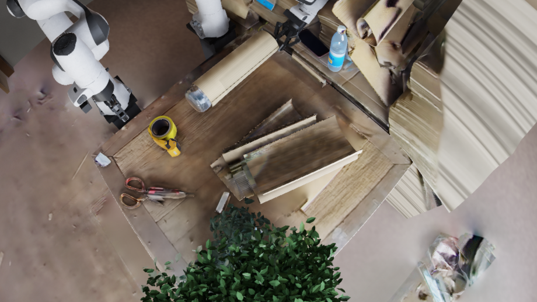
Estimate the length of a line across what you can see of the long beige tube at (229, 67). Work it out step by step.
Actual size ≈ 12.2 cm
Edges: (221, 59), (241, 81)
Size in the image = √((241 - 221)² + (81 - 59)²) = 30 px
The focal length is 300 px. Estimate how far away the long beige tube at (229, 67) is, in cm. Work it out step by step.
Depth = focal length × actual size / size in the image = 300 × 12.2 / 30 = 122.0 cm
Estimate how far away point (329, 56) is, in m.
1.125
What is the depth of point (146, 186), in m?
1.133
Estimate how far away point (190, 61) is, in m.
2.211
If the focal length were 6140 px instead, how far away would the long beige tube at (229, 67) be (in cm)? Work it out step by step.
Depth = focal length × actual size / size in the image = 6140 × 12.2 / 30 = 2496.9 cm
